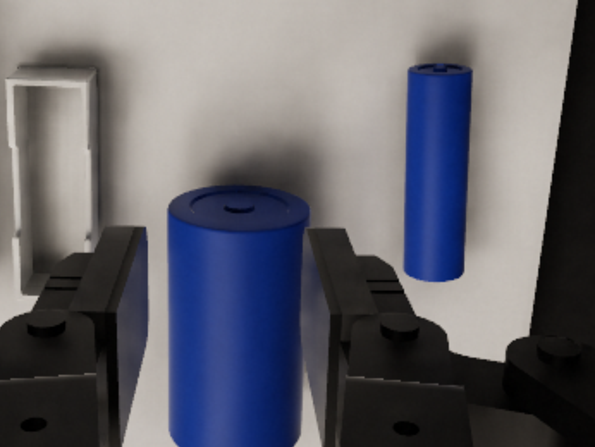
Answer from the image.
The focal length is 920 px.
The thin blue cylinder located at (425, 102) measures 0.5 in across.
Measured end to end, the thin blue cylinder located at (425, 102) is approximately 2.0 in.
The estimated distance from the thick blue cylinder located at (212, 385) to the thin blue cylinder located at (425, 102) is 3.1 in.
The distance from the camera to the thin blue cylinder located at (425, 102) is 8.1 in.
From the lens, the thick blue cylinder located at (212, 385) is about 8.1 in away.
